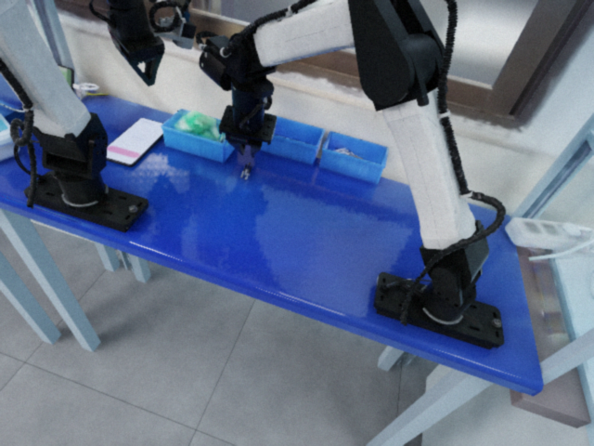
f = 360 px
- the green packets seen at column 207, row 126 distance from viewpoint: 77 centimetres
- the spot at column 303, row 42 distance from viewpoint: 47 centimetres
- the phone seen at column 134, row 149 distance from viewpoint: 75 centimetres
